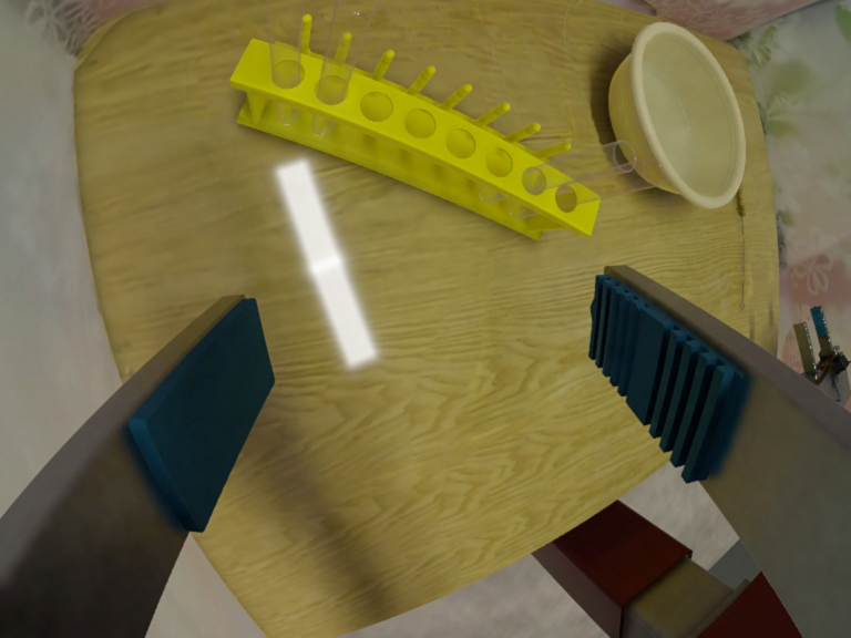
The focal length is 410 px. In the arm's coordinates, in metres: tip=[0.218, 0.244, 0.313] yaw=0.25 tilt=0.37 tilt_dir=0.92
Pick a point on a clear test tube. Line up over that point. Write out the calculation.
Clear test tube: pixel (621, 161)
Spot straight below the gripper: (326, 277)
Error right in the picture ≈ 0.157 m
Error up in the picture ≈ 0.064 m
Picture right, in the arm's axes = (cos(yaw), sin(yaw)) = (cos(0.25), sin(0.25)) = (0.969, 0.247)
Picture up, in the arm's axes = (-sin(yaw), cos(yaw)) = (-0.247, 0.969)
Move = error right × picture right + error up × picture up = 0.157 × (0.969, 0.247) + 0.064 × (-0.247, 0.969) = (0.136, 0.101) m
Goal = tip + move = (0.218, 0.244) + (0.136, 0.101) = (0.354, 0.345) m
Distance to move = √(0.136² + 0.101²) = 0.169 m
Lined up already (within 0.02 m)? 0.169 ≥ 0.02, so no
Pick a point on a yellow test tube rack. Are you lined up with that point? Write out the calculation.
Yellow test tube rack: pixel (405, 134)
Spot straight below the gripper: (326, 277)
Error right in the picture ≈ 0.050 m
Error up in the picture ≈ 0.095 m
Picture right, in the arm's axes = (cos(yaw), sin(yaw)) = (cos(0.25), sin(0.25)) = (0.969, 0.247)
Picture up, in the arm's axes = (-sin(yaw), cos(yaw)) = (-0.247, 0.969)
Move = error right × picture right + error up × picture up = 0.050 × (0.969, 0.247) + 0.095 × (-0.247, 0.969) = (0.025, 0.104) m
Goal = tip + move = (0.218, 0.244) + (0.025, 0.104) = (0.243, 0.348) m
Distance to move = √(0.025² + 0.104²) = 0.107 m
Lined up (within 0.02 m)? 0.107 ≥ 0.02, so no
